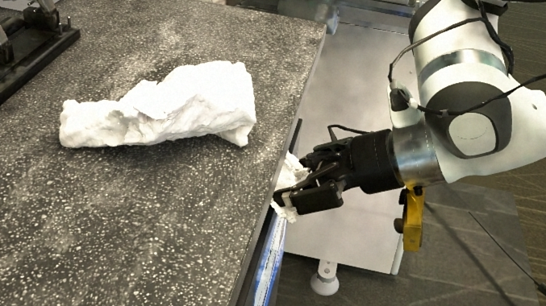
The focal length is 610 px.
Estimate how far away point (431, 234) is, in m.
1.881
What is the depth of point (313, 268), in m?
1.693
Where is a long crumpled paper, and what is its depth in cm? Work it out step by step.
Position in the image: (189, 113)
Edges: (62, 105), (253, 103)
Size in pixels = sqrt((253 - 62)^2 + (105 - 103)^2) = 191 px
Real size: about 19.4 cm
Distance = focal length * real size / size in pixels = 610 * 19.4 / 191 = 62.0 cm
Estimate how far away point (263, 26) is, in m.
0.960
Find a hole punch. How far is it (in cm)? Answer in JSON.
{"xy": [18, 43], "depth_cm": 75.7}
